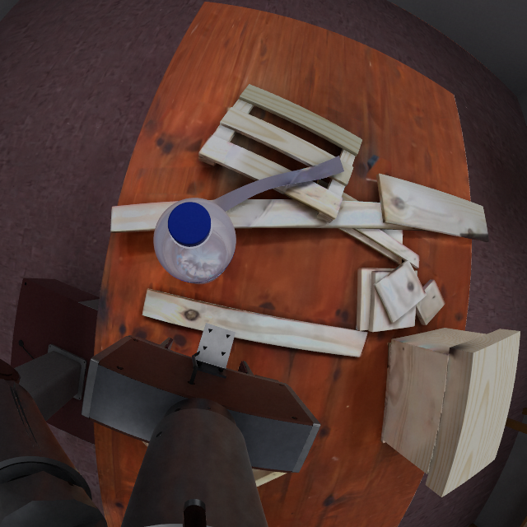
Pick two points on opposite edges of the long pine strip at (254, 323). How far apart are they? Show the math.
Physical span ≈ 4.7 cm
Edge pixels: (251, 340), (257, 313)
Span in the image = √((257 − 251)² + (340 − 313)²) = 28 px
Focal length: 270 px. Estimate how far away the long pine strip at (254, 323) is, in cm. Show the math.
Distance = focal length × physical span / span in the image = 270 × 4.7 / 28 = 45.3 cm
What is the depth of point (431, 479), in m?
0.311
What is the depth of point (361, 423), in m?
0.479
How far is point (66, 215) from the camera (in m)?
1.123
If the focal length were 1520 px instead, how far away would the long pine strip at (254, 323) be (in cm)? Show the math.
Distance = focal length × physical span / span in the image = 1520 × 4.7 / 28 = 255.1 cm
